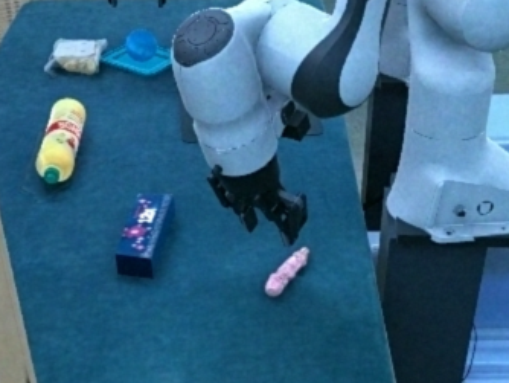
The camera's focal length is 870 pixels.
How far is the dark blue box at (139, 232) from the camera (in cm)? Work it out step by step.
Real size ≈ 6.1 cm
Opposite edges: (125, 228), (165, 241)
Size in the image = √((165 - 125)² + (241 - 228)²) = 42 px
Distance from the camera = focal length × real size / size in the image = 870 × 6.1 / 42 = 126.4 cm
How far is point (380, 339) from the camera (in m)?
1.081
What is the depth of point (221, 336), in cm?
109.3
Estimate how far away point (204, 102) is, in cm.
91.3
